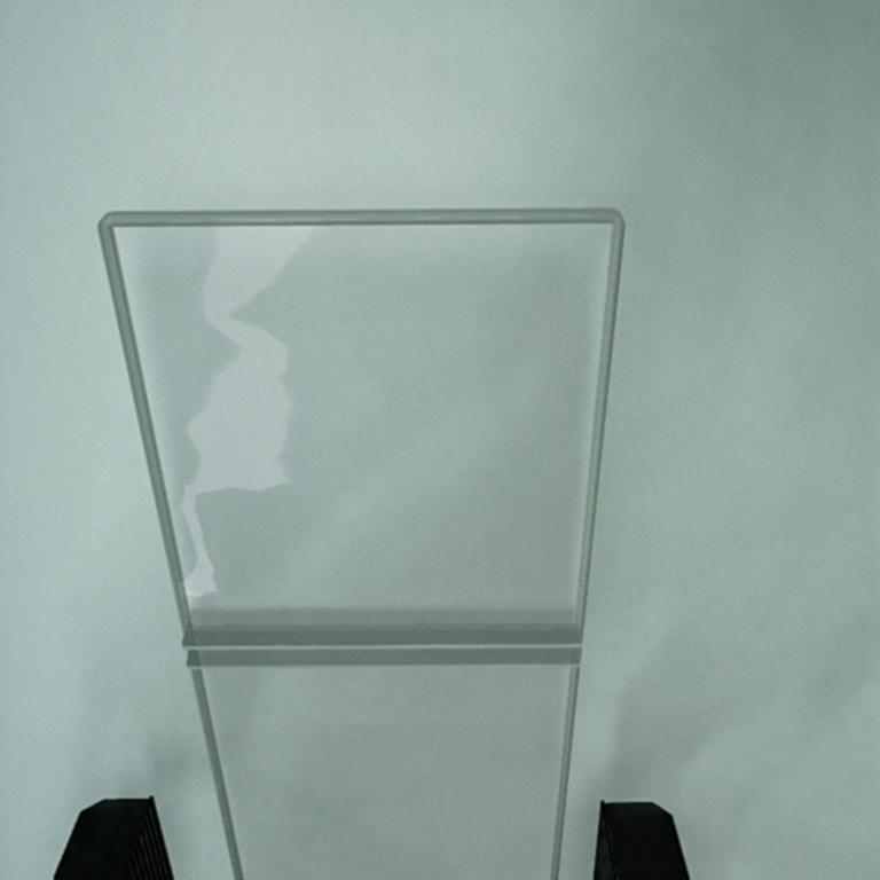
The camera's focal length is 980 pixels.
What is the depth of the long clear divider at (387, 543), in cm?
11.2
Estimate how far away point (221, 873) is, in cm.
15.0
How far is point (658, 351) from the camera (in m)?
0.104
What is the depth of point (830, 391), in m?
0.107
